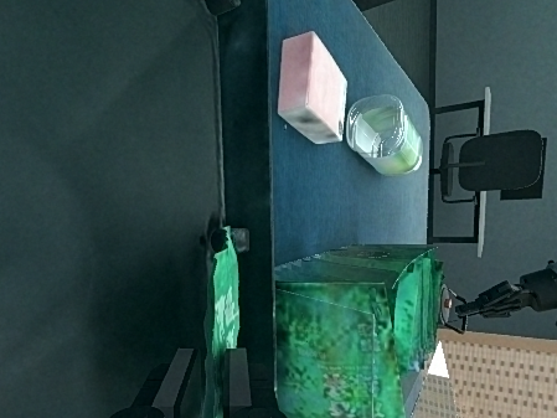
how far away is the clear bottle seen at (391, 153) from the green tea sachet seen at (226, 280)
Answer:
329 millimetres
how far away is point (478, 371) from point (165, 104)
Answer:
1064 millimetres
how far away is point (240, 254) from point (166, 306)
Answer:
54 millimetres
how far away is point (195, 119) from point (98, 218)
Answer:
76 millimetres
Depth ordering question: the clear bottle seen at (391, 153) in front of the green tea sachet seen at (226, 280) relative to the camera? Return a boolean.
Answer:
false
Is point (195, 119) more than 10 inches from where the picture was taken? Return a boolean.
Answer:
false
